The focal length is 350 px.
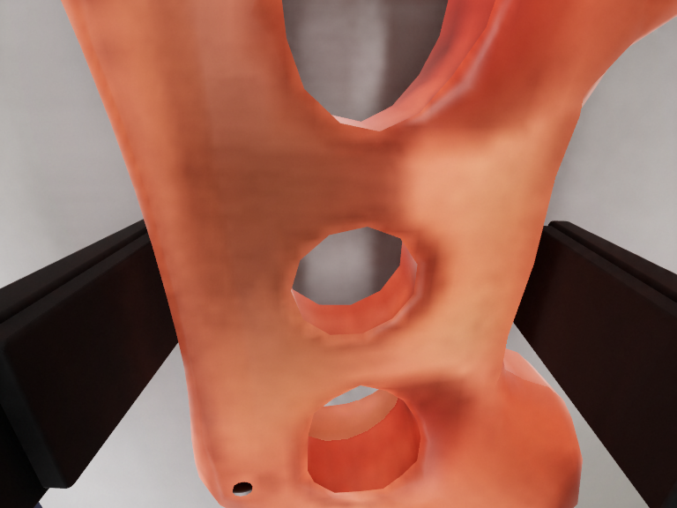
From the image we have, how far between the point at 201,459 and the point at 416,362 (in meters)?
0.045

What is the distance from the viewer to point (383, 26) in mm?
84

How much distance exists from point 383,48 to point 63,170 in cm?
9.1

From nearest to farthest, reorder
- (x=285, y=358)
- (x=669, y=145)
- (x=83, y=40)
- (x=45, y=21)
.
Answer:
(x=83, y=40), (x=285, y=358), (x=45, y=21), (x=669, y=145)

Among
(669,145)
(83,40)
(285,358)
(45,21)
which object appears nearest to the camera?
(83,40)

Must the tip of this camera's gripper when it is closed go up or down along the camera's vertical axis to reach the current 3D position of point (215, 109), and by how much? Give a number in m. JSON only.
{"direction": "up", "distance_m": 0.019}

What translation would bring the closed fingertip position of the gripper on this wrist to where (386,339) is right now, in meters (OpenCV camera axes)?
(0.004, 0.011, -0.017)

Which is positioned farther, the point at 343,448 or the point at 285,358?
the point at 343,448

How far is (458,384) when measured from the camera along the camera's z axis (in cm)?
6.5

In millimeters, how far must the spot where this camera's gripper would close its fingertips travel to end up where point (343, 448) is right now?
44

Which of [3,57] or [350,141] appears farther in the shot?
[3,57]

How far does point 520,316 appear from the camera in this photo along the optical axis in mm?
73

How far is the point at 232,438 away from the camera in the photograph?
6.2 centimetres

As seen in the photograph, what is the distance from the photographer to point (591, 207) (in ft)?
0.357

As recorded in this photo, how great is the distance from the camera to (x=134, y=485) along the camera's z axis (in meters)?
0.159

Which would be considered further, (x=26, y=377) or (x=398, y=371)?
(x=398, y=371)

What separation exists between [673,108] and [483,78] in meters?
0.097

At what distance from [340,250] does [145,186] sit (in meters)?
0.074

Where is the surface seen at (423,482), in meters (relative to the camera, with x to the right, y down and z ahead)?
(0.018, 0.047, 0.071)

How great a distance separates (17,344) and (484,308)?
0.204 feet

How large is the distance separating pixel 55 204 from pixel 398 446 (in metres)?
0.111

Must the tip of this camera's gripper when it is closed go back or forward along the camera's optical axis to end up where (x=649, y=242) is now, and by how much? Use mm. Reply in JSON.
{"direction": "forward", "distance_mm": 41}

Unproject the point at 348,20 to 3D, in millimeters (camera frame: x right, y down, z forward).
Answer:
(2, -56, 83)

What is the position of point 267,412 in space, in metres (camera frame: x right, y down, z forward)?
(-0.012, 0.027, 0.060)

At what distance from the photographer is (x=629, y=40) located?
4.0cm

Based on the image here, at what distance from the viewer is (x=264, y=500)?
0.071 meters

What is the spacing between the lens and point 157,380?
131 millimetres
